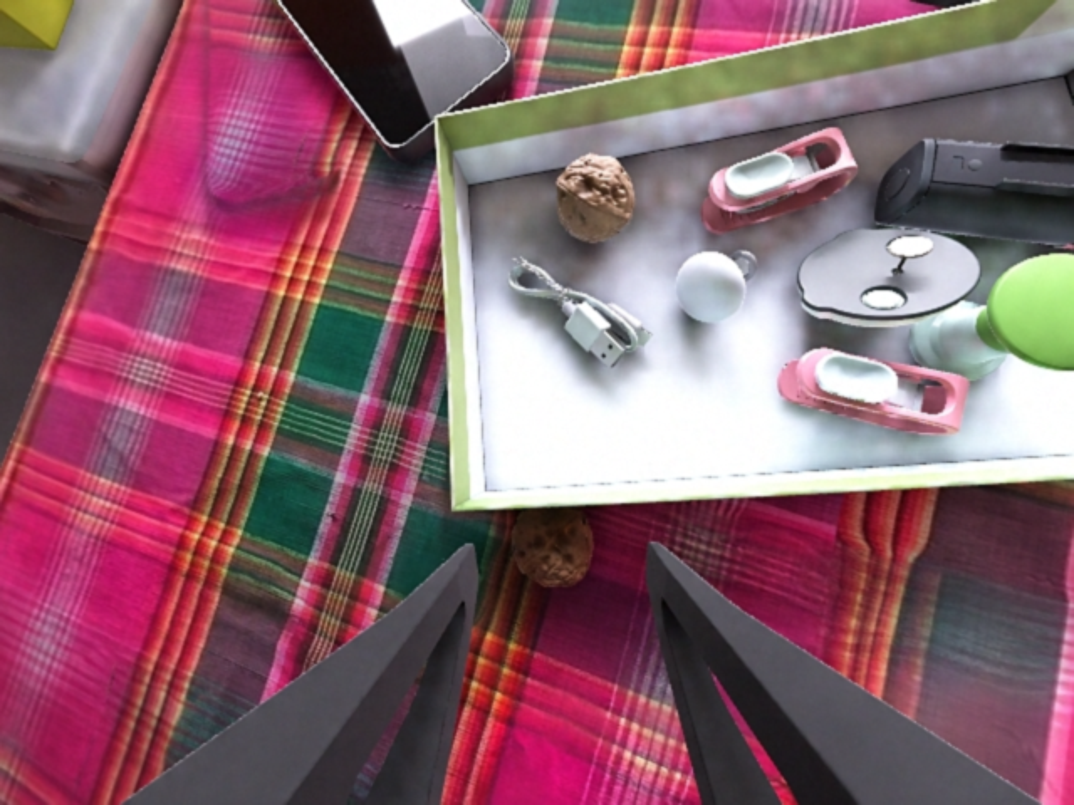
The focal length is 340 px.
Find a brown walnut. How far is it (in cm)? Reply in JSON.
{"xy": [549, 537], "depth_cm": 11.9}
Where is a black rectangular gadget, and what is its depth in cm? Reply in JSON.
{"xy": [937, 171], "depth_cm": 11.6}
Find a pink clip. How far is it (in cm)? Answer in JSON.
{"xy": [745, 205], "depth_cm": 12.8}
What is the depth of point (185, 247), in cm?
18.9
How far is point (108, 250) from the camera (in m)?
0.197
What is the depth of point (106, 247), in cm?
19.7
